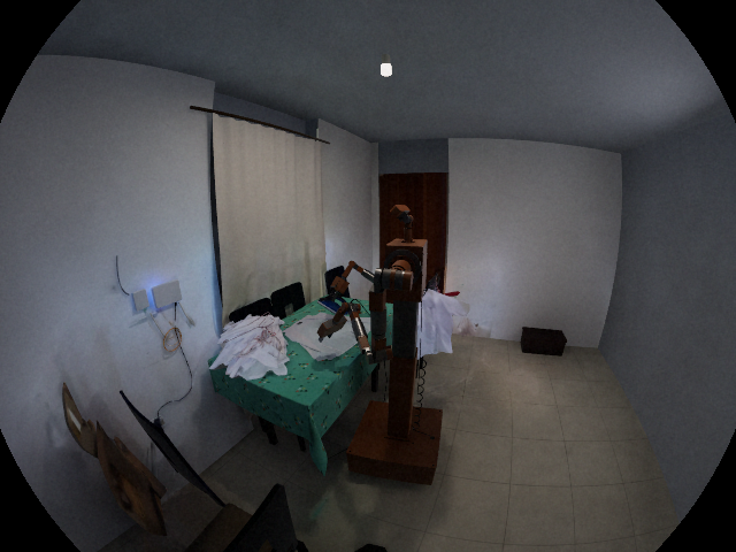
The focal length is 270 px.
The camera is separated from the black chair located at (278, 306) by 2.09 meters.
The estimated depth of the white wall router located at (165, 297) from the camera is 1.19 meters.
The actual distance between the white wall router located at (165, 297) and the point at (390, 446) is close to 1.59 meters.
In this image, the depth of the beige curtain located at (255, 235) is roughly 1.82 meters.
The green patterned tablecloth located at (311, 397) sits 1.19 meters from the camera.
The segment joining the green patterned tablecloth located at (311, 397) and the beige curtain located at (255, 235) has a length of 1.19 meters.
